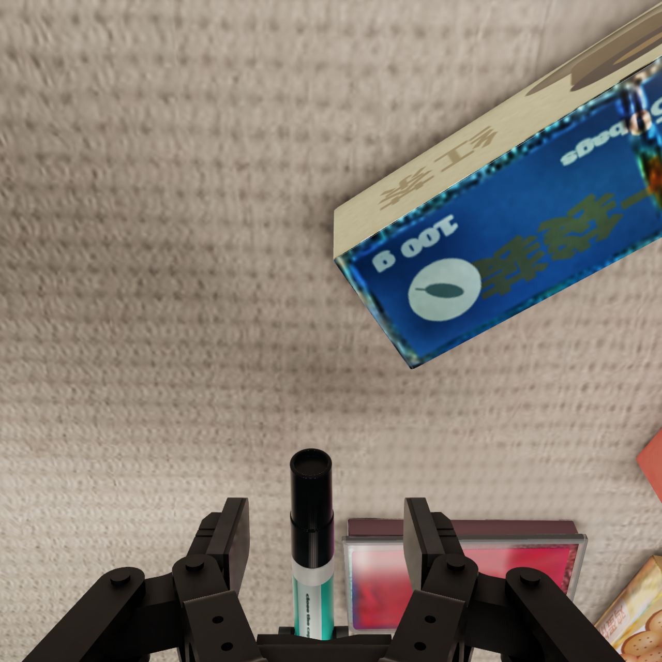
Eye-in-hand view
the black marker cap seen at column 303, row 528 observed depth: 20.1 centimeters
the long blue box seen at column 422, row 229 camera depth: 17.6 centimeters
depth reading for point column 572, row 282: 18.6 centimeters
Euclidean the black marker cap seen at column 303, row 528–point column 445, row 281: 9.6 centimeters
